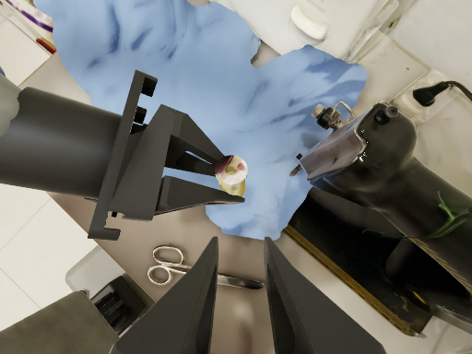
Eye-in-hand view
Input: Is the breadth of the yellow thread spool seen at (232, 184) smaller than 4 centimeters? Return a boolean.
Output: True
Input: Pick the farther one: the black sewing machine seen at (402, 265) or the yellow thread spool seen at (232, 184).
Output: It would be the black sewing machine.
